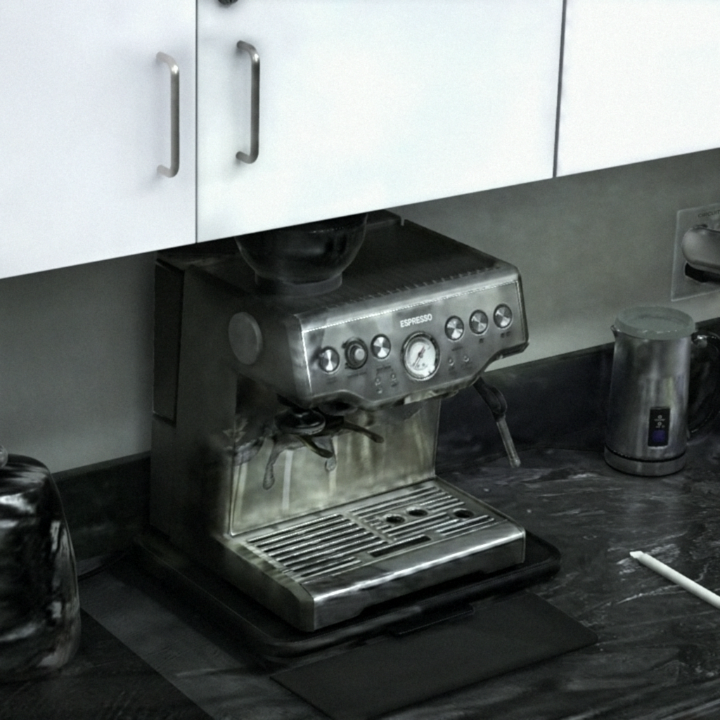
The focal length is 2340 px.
<question>Depth to the black mat at x=358, y=676, please.
A. 2.3 meters B. 1.1 meters</question>
<answer>A</answer>
<question>Is the silver milk frother jug at x=644, y=399 in excess of 4 meters from the lens?
A. No B. Yes</question>
<answer>A</answer>
<question>Looking at this photo, what's the depth of the drip tray grid at x=432, y=517?
A. 3.8 meters B. 1.6 meters C. 2.5 meters D. 5.9 meters</question>
<answer>C</answer>
